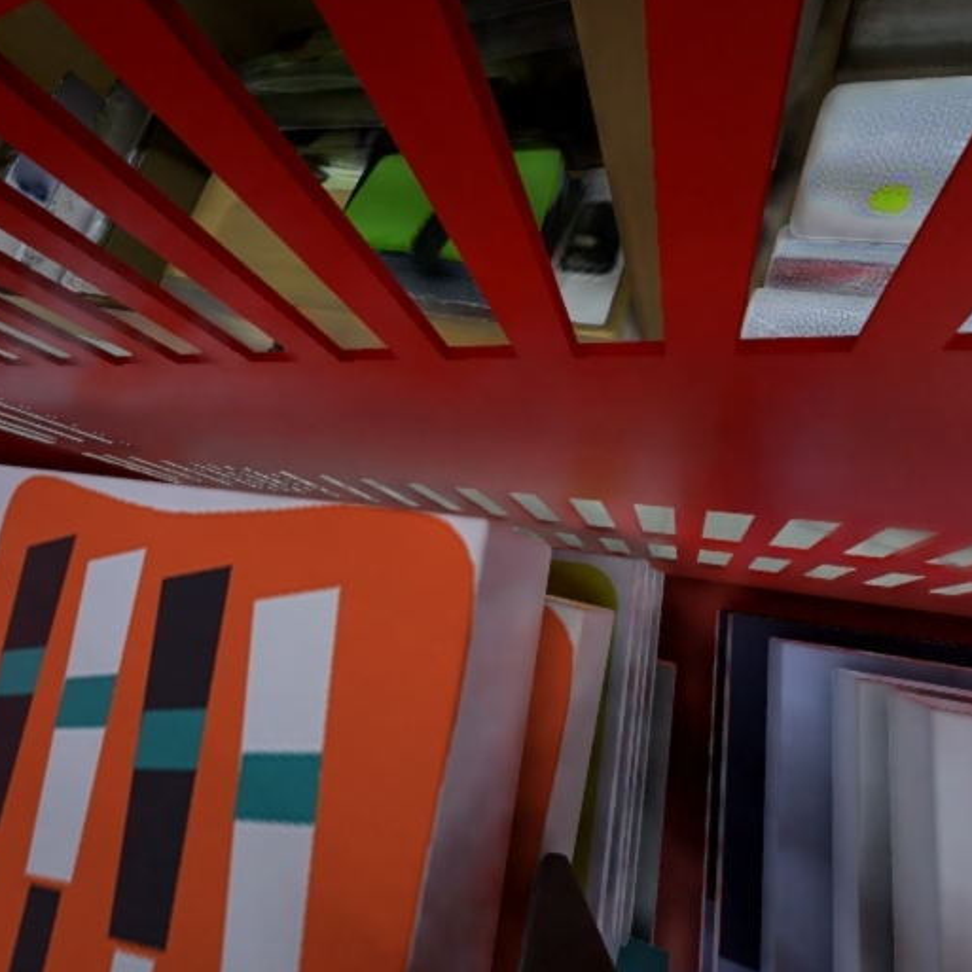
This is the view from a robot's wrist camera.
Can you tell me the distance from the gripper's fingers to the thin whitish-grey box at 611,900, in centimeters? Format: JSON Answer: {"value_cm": 5.3}
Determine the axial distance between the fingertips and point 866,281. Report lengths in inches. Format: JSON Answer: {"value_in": 7.3}
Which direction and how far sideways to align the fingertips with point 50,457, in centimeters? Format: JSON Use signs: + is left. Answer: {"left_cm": 19.0}
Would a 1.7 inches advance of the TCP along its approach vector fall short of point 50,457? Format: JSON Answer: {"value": true}
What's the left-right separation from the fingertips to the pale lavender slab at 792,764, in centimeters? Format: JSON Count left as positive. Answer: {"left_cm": -5.8}
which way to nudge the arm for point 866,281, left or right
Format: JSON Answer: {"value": "right"}
